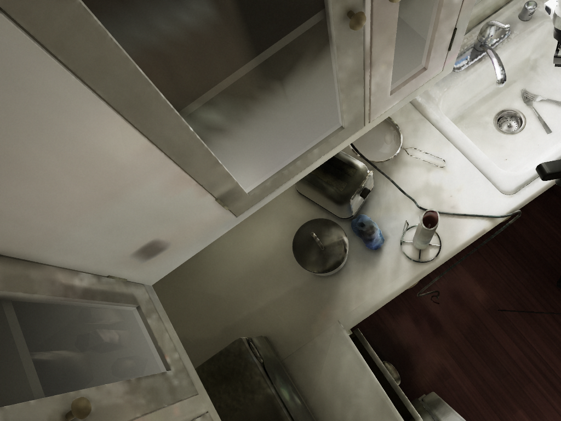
Between point [136, 86] and the faucet located at [488, 32], the one lying at greater depth is the faucet located at [488, 32].
The wire paper towel holder located at [419, 258] and point [511, 120] are 0.76 meters apart.
The direct distance between the wire sieve located at [381, 151] and the faucet located at [488, 32] works out to 0.52 meters.
